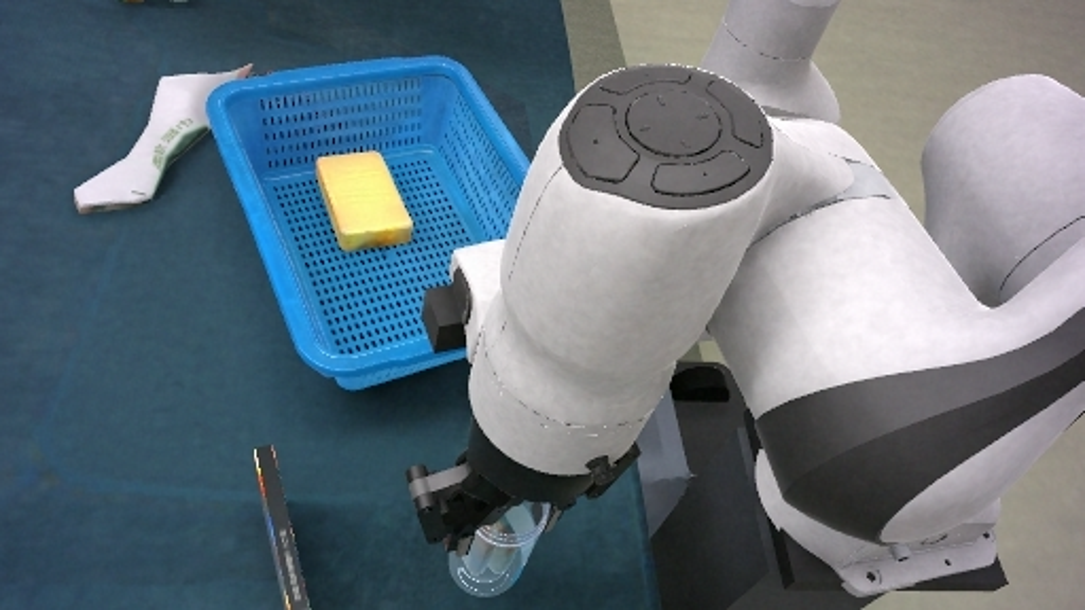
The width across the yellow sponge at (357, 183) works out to 7.1 centimetres.
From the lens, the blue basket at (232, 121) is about 77.6 centimetres away.
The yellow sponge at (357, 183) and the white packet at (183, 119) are 19.5 centimetres apart.
